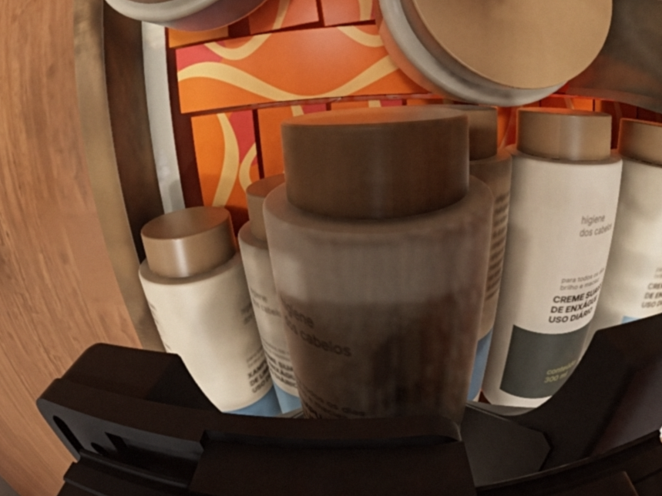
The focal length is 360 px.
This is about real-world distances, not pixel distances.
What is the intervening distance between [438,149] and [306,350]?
0.06 meters

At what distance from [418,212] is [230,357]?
133mm

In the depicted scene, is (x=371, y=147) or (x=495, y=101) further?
(x=495, y=101)

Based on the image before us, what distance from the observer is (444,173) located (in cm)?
6.8

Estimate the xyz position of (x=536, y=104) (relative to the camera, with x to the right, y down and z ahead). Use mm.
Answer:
(105, -71, 153)

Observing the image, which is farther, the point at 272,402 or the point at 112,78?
the point at 272,402

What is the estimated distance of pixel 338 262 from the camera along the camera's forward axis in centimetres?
6.8

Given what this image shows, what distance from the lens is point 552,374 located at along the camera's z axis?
0.15 meters

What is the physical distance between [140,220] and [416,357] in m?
0.15

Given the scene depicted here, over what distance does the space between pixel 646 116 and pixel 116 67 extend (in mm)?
293

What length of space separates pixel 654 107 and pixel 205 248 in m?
0.19

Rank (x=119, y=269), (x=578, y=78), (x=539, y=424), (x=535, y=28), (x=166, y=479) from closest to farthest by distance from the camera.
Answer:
(x=166, y=479) < (x=539, y=424) < (x=535, y=28) < (x=578, y=78) < (x=119, y=269)

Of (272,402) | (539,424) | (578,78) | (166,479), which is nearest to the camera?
(166,479)

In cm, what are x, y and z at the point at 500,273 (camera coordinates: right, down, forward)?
(7.3, 1.3, 14.5)

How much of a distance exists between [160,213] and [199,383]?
9.5 centimetres

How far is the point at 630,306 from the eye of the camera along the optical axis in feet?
0.46

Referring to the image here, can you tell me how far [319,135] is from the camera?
2.60 inches

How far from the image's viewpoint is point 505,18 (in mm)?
84

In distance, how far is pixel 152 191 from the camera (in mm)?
182

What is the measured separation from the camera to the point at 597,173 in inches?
4.37

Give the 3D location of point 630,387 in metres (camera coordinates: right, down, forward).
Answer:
(0.042, 0.022, 0.038)

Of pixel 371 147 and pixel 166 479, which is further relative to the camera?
pixel 371 147

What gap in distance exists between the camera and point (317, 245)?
6.9 centimetres
